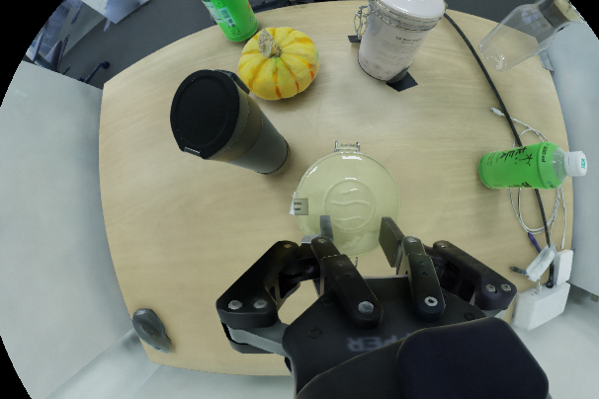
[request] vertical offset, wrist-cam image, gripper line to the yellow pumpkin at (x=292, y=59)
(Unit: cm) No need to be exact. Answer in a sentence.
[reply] For the arm to point straight at the yellow pumpkin, its up/down shift in the gripper's own frame is 17cm up.
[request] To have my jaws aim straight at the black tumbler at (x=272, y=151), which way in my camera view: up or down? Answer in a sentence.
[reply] For the fingers to point right at the black tumbler at (x=272, y=151), the wrist-cam view says move up.
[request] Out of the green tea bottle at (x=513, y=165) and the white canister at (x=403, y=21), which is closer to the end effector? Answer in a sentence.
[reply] Checking the green tea bottle at (x=513, y=165) against the white canister at (x=403, y=21), the one nearer my gripper is the white canister.
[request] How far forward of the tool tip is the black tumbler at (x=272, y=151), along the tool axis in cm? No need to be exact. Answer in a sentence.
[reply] Looking down the gripper's axis, the fingertips are behind the black tumbler at (x=272, y=151) by 9cm.
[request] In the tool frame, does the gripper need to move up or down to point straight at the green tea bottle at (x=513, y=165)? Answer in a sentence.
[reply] To aim directly at the green tea bottle at (x=513, y=165), the end effector must shift, in its own frame, up.
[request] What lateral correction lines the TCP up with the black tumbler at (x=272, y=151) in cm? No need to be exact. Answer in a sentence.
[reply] The sideways correction needed to align the end effector with the black tumbler at (x=272, y=151) is 8cm to the left.
